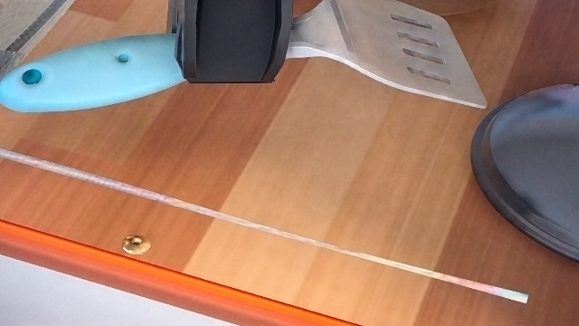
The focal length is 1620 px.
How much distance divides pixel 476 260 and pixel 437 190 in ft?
0.099

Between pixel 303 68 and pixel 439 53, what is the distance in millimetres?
62

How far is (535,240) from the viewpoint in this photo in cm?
42.9

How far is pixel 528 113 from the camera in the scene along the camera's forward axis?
0.463 meters

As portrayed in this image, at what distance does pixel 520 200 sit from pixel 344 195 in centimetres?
4.7

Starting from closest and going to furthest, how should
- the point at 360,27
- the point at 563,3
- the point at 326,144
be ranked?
the point at 360,27 → the point at 326,144 → the point at 563,3

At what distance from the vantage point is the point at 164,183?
1.420 ft

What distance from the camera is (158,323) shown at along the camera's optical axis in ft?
1.363

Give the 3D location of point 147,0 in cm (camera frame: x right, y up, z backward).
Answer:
(-4.5, 5.1, -50.9)

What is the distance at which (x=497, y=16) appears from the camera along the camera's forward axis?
1.726ft

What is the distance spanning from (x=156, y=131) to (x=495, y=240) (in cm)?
9.9

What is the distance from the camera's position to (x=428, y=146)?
1.514 feet

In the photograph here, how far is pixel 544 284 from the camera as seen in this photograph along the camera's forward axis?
417 mm

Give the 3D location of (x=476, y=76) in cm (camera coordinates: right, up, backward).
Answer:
(5.7, 2.6, -49.5)

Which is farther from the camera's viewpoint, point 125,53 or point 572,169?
point 572,169

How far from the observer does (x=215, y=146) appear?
44.9 cm

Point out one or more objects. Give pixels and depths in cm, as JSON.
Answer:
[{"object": "slotted metal spatula", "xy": [355, 42], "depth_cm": 42.0}]

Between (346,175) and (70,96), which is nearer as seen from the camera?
(70,96)
